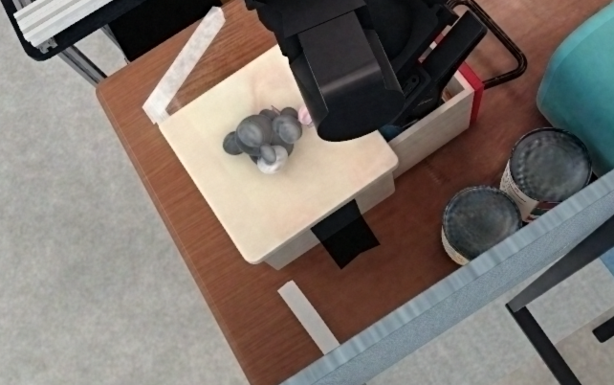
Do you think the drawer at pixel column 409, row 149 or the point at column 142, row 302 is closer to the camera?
drawer at pixel column 409, row 149
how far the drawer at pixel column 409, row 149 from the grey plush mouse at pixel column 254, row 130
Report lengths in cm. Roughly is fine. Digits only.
15
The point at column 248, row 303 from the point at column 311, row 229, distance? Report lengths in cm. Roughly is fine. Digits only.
11
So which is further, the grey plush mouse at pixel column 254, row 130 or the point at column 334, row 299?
point at column 334, row 299
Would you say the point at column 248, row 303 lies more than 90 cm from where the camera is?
No.
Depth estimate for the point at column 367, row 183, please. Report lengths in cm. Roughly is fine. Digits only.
52
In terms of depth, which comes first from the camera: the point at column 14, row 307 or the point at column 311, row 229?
point at column 311, row 229
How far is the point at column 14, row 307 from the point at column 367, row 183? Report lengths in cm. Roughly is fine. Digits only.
111
